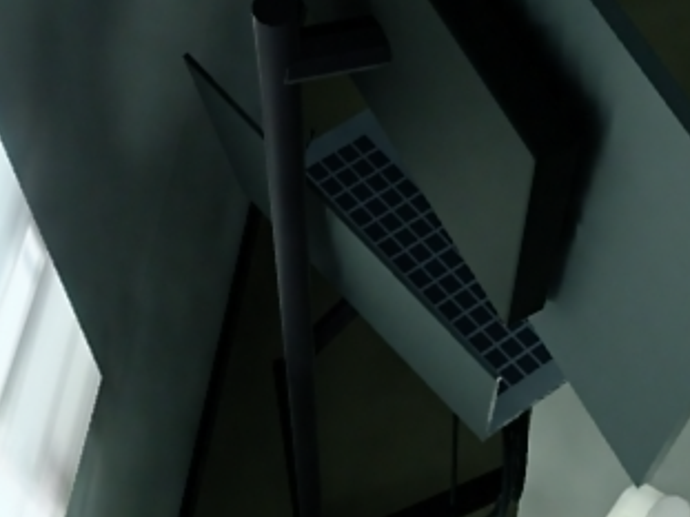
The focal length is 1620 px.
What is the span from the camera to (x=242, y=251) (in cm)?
242.1

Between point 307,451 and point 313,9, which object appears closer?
point 313,9

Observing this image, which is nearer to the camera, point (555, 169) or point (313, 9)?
point (555, 169)

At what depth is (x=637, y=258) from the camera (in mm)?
966

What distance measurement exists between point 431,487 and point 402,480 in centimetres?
4.2

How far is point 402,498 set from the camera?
2321 mm

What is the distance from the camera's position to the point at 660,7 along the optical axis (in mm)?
2674

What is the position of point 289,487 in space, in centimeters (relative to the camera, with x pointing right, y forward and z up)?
(-7.9, 231.3, -32.6)

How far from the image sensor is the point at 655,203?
2.993 ft

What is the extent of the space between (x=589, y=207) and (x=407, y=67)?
0.155 m

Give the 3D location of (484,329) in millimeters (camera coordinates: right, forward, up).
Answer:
(127, 1471, -64)

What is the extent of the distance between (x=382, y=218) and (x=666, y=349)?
22.18 inches

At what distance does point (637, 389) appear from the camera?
105.1 cm

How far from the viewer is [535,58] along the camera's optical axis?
0.979 metres

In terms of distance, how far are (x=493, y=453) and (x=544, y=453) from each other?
0.774 metres

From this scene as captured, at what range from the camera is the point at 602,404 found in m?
1.121

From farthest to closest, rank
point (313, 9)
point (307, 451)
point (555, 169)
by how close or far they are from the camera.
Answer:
1. point (307, 451)
2. point (313, 9)
3. point (555, 169)

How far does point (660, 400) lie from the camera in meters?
1.025

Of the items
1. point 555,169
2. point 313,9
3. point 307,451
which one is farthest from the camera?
point 307,451

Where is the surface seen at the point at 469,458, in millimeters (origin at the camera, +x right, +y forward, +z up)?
(179, 2347, -288)

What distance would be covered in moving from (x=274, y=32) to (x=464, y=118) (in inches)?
5.13

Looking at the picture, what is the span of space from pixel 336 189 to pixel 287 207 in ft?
0.994
